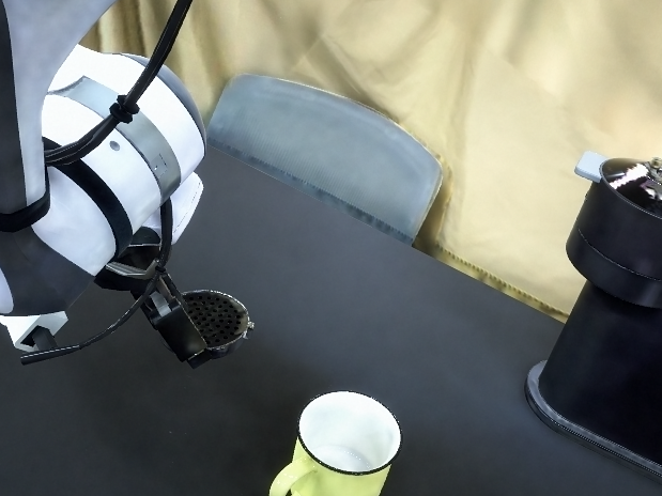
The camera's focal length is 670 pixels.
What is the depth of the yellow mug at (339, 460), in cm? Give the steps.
True size ≈ 8.5 cm
Opposite edges: (296, 443), (386, 478)
Size in the image = √((386 − 296)² + (478 − 443)²) = 97 px
Depth = focal length × true size / size in the image = 670 × 8.5 / 97 = 58.7 cm
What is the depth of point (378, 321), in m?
0.868
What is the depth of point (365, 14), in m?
1.150
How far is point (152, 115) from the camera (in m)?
0.411
